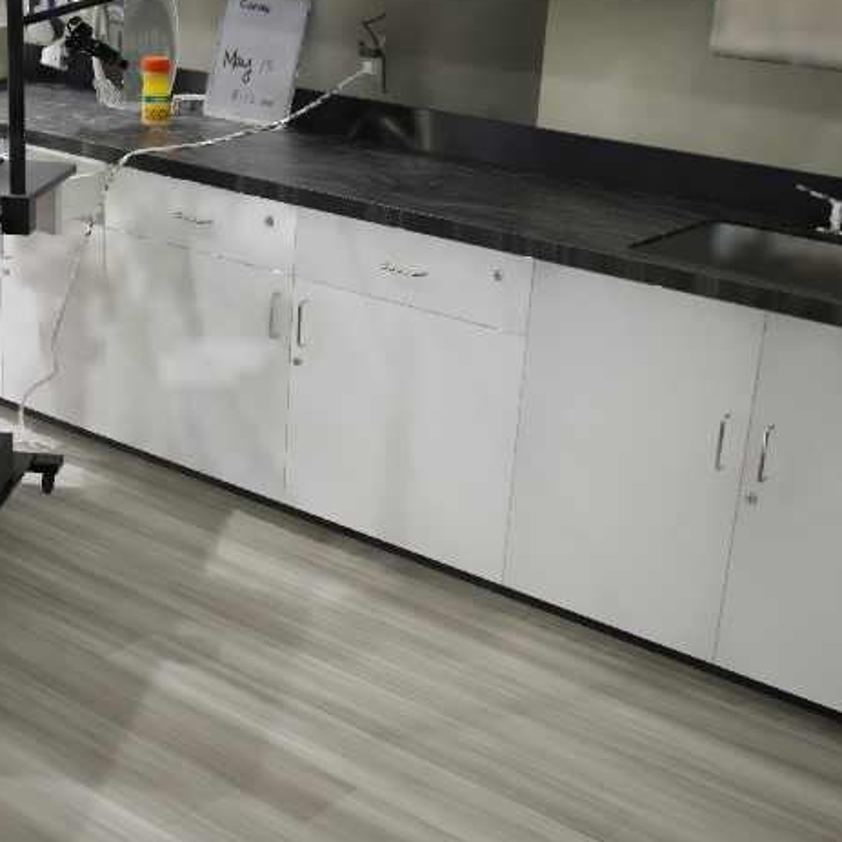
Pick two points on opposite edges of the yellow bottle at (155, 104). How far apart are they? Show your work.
True size ~ 13.6 cm
Endpoints: (155, 73), (155, 127)
Size in the image = 127 - 73 = 54 px
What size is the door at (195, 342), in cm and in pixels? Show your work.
True size ~ 54.5 cm
Endpoints: (190, 467), (200, 251)
Size in the image = sqrt((200 - 190)**2 + (467 - 251)**2) = 216 px
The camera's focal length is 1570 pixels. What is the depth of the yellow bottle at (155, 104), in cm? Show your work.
Depth = focal length * true size / size in the image = 1570 * 13.6 / 54 = 395.4 cm
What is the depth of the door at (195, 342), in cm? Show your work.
Depth = focal length * true size / size in the image = 1570 * 54.5 / 216 = 396.1 cm
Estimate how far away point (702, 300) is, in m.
2.862
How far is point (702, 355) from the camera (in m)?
2.888
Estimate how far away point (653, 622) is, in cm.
309.5
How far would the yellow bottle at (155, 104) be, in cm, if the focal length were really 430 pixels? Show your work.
Depth = focal length * true size / size in the image = 430 * 13.6 / 54 = 108.3 cm
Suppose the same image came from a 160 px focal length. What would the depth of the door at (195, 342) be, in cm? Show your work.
Depth = focal length * true size / size in the image = 160 * 54.5 / 216 = 40.4 cm
